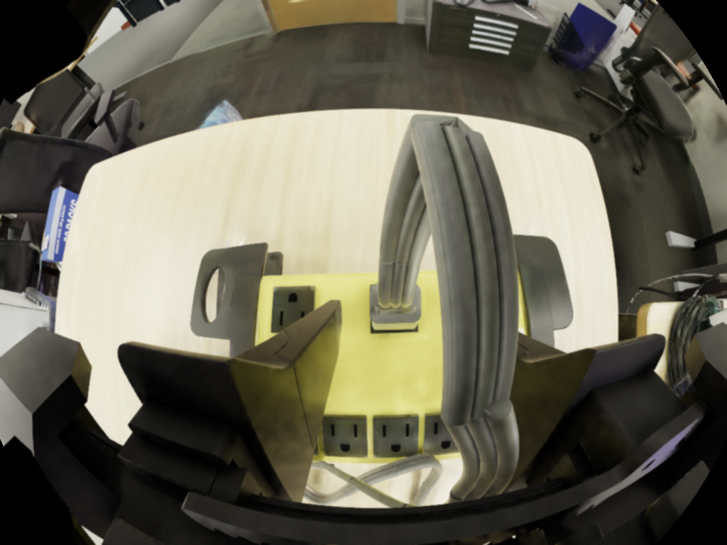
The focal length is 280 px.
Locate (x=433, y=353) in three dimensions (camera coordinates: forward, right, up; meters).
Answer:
(0.141, 0.038, -0.044)

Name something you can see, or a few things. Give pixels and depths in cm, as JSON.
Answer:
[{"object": "grey cable", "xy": [431, 176], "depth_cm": 2.7}]

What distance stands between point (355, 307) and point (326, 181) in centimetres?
11.3

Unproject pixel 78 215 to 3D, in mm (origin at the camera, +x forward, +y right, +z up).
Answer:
(246, -426, 85)

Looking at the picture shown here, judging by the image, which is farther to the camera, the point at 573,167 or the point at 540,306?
the point at 573,167

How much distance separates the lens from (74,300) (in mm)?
219

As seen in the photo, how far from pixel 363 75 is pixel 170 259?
4.849ft

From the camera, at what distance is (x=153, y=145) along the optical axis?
9.70 inches

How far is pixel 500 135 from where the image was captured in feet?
0.685

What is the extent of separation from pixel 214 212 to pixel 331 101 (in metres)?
1.284

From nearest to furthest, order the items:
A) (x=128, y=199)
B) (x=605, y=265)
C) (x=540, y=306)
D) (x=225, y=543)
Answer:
(x=225, y=543) < (x=540, y=306) < (x=605, y=265) < (x=128, y=199)

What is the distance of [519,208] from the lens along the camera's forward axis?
7.67 inches

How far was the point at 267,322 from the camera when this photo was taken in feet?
0.501

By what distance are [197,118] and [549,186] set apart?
182.4 centimetres

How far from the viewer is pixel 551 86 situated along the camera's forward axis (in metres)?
1.153

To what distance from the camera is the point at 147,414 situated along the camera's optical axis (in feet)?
0.121

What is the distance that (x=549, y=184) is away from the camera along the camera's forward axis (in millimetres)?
197

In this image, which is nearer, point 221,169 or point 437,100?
point 221,169
